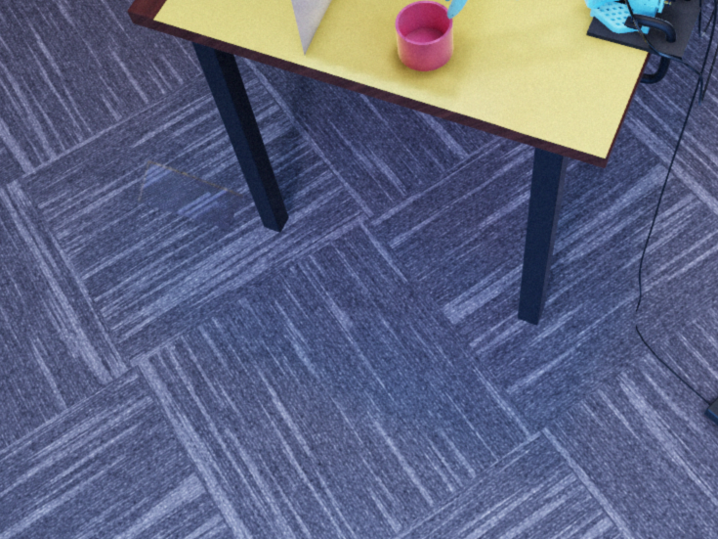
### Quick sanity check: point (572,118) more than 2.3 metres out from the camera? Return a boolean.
false

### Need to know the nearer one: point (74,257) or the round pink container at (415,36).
the round pink container at (415,36)

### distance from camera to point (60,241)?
2.16 metres

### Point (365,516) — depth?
1.80 metres

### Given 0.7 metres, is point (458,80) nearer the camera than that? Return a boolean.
false

